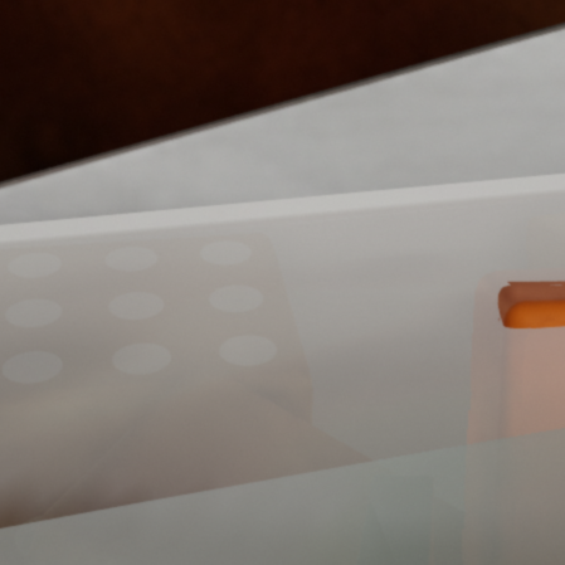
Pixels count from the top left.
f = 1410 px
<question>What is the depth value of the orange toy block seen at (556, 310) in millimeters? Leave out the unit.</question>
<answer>151</answer>
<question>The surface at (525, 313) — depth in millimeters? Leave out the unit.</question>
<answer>152</answer>
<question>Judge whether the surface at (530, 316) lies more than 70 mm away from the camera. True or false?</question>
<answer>true</answer>
